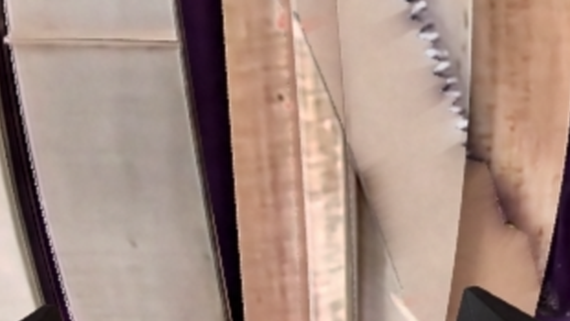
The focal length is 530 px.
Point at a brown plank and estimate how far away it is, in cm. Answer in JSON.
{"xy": [285, 101], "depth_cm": 20.7}
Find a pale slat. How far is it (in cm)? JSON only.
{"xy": [61, 11], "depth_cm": 19.7}
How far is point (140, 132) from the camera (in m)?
0.208
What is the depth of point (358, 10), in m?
0.196
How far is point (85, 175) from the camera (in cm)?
21.2
